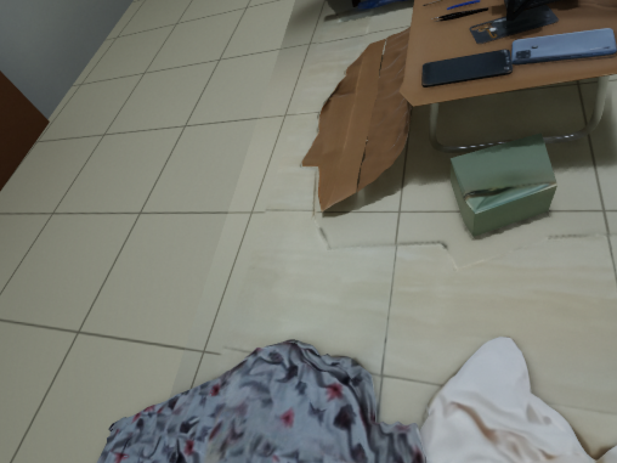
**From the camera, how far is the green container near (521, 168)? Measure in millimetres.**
About 880 mm.

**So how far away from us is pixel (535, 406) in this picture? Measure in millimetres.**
About 699 mm.

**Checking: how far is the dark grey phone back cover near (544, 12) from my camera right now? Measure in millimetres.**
About 896 mm.

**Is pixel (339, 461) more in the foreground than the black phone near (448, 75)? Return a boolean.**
True

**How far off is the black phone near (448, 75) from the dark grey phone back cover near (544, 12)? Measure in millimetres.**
About 253 mm.

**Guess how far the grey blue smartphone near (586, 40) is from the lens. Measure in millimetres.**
About 804 mm.

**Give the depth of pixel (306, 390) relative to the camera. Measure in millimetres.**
About 767 mm.

